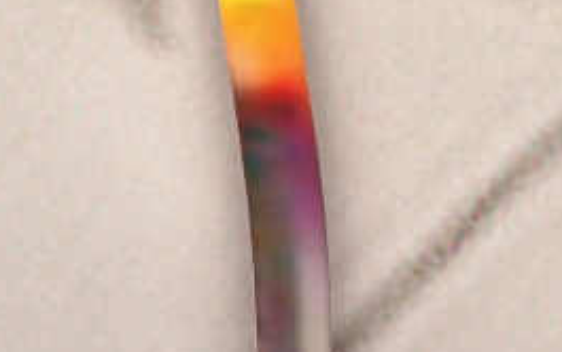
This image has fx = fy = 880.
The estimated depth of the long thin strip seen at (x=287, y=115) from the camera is twelve centimetres.
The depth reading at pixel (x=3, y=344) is thirteen centimetres.
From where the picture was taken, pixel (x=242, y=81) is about twelve centimetres away.
